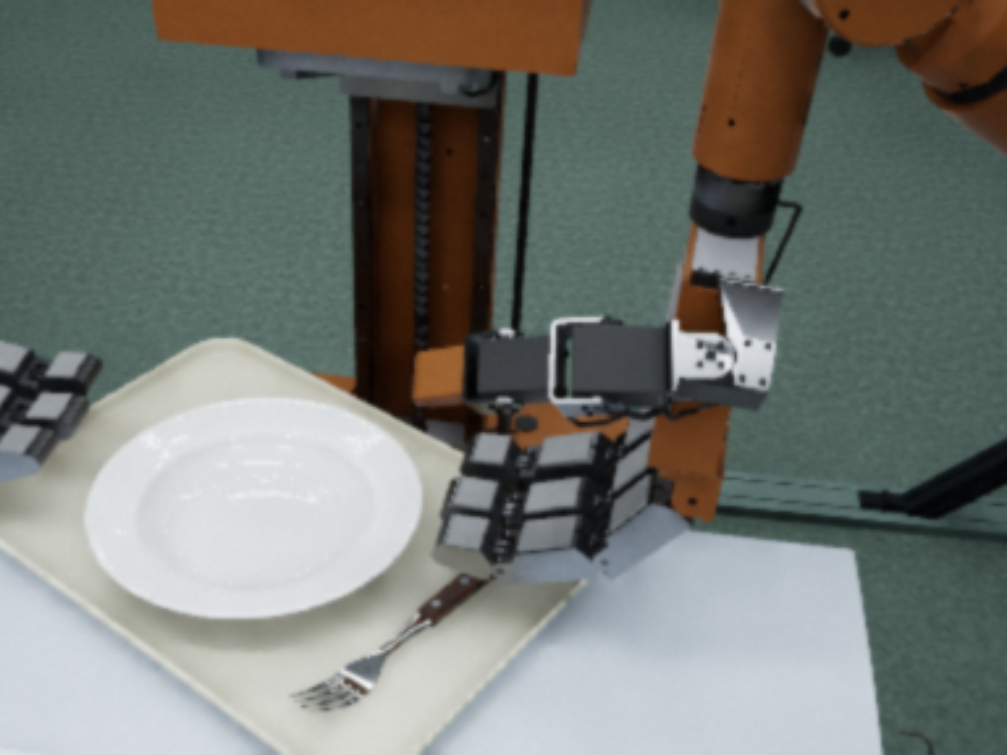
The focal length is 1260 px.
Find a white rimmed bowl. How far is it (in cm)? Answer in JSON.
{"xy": [263, 528], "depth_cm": 82.2}
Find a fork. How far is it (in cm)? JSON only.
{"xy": [447, 599], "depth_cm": 77.3}
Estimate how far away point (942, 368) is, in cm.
214.5
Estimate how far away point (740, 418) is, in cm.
202.1
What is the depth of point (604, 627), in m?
0.779
